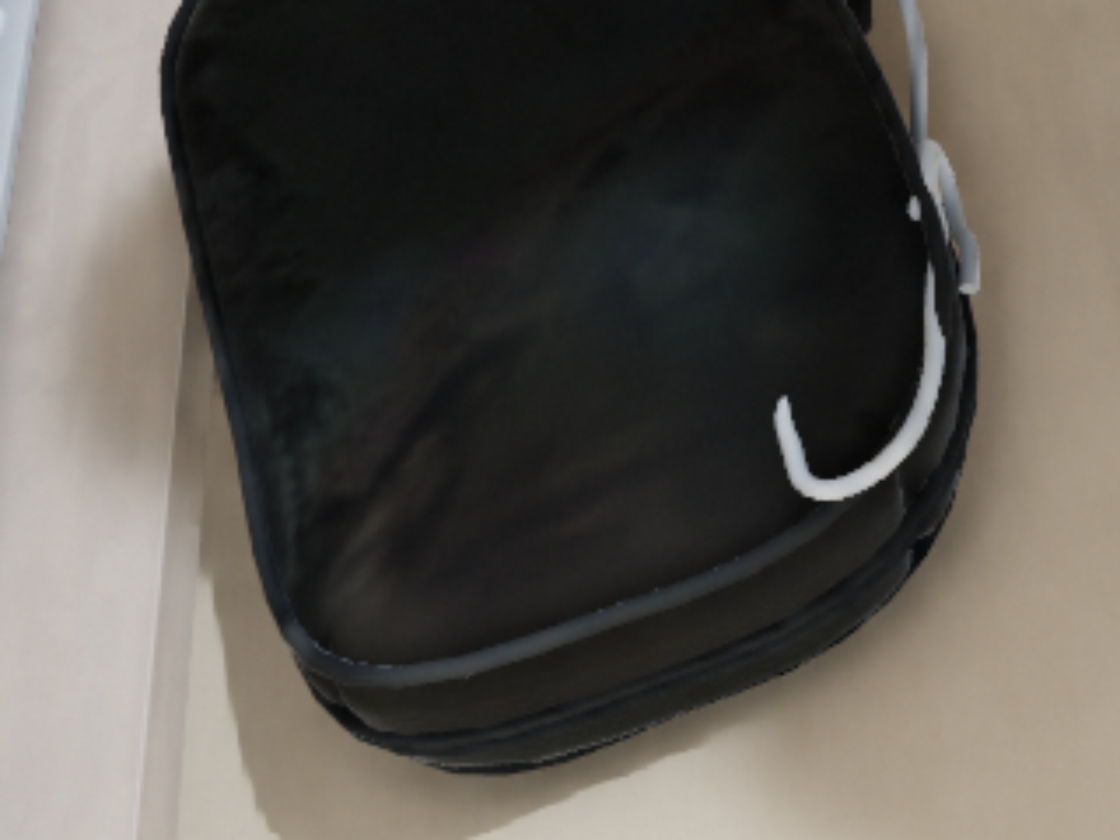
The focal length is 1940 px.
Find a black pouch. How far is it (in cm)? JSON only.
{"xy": [530, 554], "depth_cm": 35.5}
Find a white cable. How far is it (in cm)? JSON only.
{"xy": [953, 215], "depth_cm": 38.5}
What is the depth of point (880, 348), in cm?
35.5
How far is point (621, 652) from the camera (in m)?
0.36
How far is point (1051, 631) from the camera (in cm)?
37.1
